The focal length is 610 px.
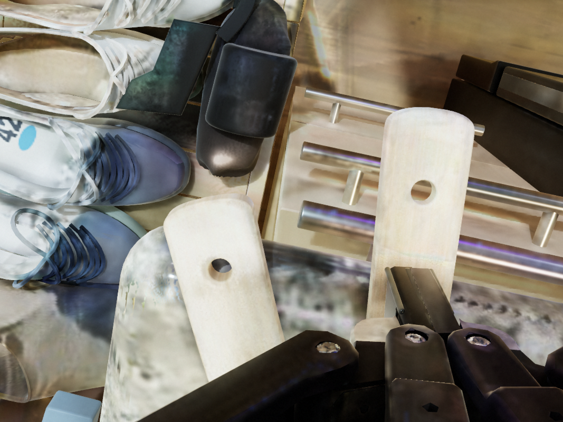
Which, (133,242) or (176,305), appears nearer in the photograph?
(176,305)

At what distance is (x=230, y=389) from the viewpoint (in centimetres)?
10.4

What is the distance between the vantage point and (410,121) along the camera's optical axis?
17.1 centimetres

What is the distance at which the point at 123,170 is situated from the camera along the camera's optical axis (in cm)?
54.5

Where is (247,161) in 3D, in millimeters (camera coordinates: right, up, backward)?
(-29, 43, -530)

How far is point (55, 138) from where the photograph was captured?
574 millimetres

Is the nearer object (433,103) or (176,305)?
(176,305)

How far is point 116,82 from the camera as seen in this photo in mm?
501

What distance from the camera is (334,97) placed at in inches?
25.87

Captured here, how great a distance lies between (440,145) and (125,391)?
0.420 ft

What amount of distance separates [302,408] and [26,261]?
1.799 feet

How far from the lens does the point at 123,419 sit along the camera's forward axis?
205mm

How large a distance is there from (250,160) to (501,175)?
0.804 ft

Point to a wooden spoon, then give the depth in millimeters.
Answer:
(235, 329), 183 millimeters

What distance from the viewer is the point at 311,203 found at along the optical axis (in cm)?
25.3

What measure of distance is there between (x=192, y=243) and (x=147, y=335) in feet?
0.129

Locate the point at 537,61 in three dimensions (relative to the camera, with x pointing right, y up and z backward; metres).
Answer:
(0.410, 0.239, -0.980)

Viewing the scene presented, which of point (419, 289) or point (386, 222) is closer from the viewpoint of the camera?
point (419, 289)
